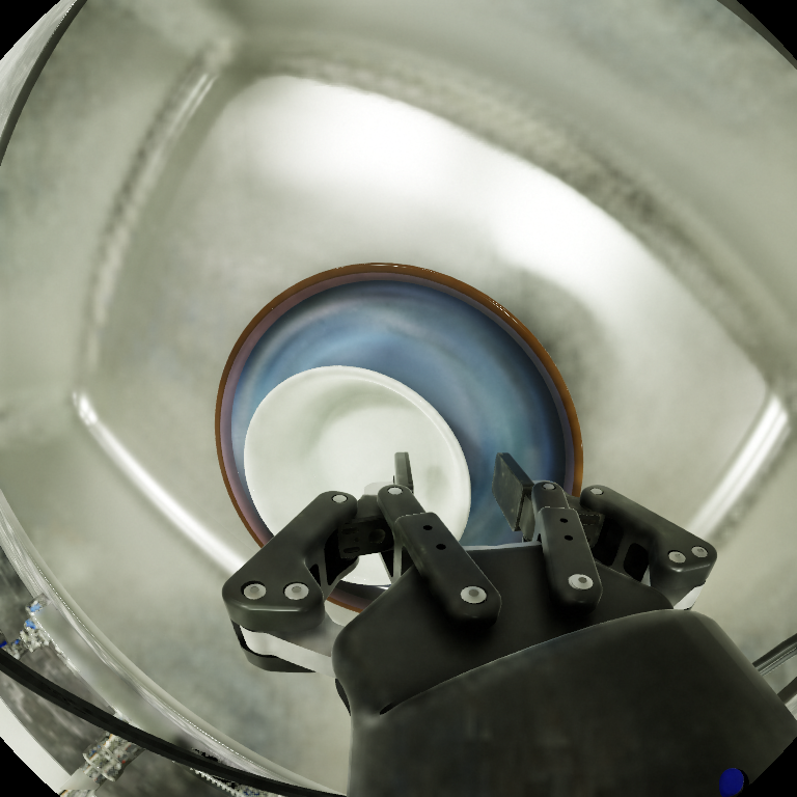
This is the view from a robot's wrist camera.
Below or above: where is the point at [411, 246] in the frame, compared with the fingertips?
Above.
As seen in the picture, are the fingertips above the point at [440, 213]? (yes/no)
No.
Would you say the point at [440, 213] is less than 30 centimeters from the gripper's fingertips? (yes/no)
Yes.
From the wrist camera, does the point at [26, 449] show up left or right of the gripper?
Left.
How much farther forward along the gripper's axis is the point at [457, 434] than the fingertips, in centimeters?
About 3 centimeters.
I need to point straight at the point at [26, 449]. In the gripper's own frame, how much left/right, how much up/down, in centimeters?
Left: 36 centimeters, then down: 2 centimeters.
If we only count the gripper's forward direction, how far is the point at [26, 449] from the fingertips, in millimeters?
About 33 millimeters.
